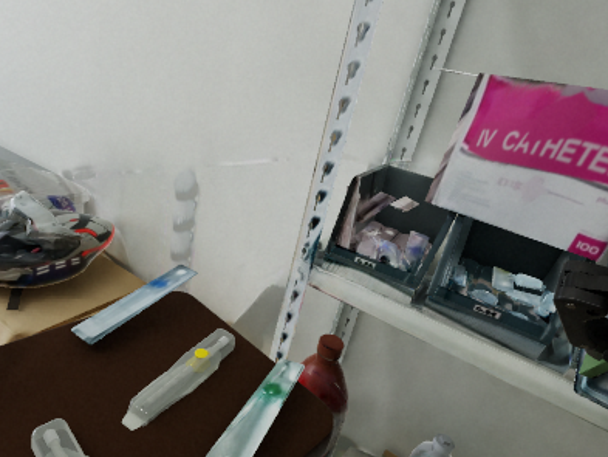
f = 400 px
<question>Find the real distance, not the image one, between pixel (594, 151) and the blue medical packet at (164, 285). Answer in a sentence.</question>
<answer>In the real scene, pixel (594, 151) and the blue medical packet at (164, 285) are separated by 42.5 cm, point to point.</answer>
<question>Find the real distance, not the image one, between pixel (426, 312) and pixel (75, 395). Answer in a sentence.</question>
<answer>In the real scene, pixel (426, 312) and pixel (75, 395) are separated by 37.8 cm, point to point.</answer>
<question>Find the real distance, not the image one, between pixel (285, 453) and pixel (392, 304). Answer in a sentence.</question>
<answer>In the real scene, pixel (285, 453) and pixel (392, 304) are separated by 25.2 cm, point to point.</answer>
<question>Find the real distance, not the image one, between pixel (71, 408) and pixel (81, 417). Answer in a sentence.</question>
<answer>In the real scene, pixel (71, 408) and pixel (81, 417) are separated by 1.2 cm, point to point.</answer>
<question>Need the farther of the blue medical packet at (164, 285) and pixel (75, 395) from the camera. Answer in a sentence.</question>
<answer>Out of the blue medical packet at (164, 285) and pixel (75, 395), the one further from the camera is the blue medical packet at (164, 285).</answer>
<question>Give the depth of pixel (71, 408) relative to the camera. Answer in a sentence.</question>
<answer>The distance between the lens and pixel (71, 408) is 27.3 cm.</answer>
